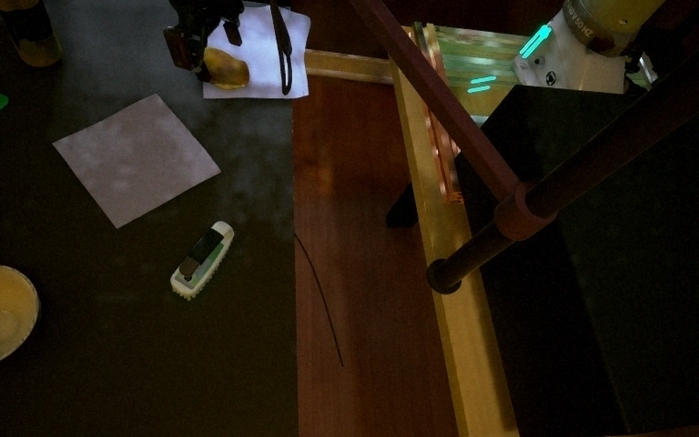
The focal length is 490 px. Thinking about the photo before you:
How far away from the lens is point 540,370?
54.4cm

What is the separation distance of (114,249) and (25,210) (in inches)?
4.93

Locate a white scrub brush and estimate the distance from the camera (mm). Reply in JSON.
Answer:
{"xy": [213, 253], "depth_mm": 639}

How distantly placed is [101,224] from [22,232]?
93mm

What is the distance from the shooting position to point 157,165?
0.704 m

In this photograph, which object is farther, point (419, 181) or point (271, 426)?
point (419, 181)

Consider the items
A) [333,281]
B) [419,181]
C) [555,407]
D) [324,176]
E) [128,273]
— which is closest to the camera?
[555,407]

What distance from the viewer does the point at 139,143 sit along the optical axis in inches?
28.06

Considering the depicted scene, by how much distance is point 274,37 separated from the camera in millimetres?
862

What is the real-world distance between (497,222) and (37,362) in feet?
1.797

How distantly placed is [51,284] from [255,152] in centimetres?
32.8

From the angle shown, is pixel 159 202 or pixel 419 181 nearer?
pixel 159 202

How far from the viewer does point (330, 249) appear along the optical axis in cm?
153.2

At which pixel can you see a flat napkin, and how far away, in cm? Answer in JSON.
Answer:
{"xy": [126, 167], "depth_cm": 69.2}

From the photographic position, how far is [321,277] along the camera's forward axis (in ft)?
4.872

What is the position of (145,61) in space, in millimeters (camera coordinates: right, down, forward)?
(-330, -254, 784)

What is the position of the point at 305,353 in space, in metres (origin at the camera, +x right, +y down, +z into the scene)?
(-0.125, 0.383, 1.373)

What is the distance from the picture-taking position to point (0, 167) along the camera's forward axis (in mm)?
655

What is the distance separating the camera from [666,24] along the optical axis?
1.737m
